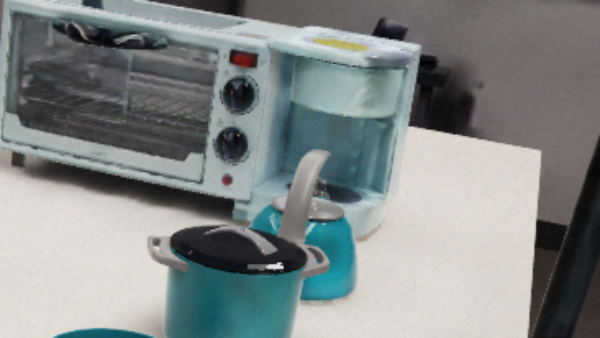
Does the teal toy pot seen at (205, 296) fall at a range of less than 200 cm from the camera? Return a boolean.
true
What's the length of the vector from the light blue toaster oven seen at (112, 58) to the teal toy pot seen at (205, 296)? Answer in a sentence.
They're about 45.6 cm apart.
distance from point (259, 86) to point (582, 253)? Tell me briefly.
About 48.5 cm.
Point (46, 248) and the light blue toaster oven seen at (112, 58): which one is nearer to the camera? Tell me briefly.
Going with point (46, 248).
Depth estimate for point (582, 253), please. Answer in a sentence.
The depth is 77.9 cm.
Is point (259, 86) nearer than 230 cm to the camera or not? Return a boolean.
true
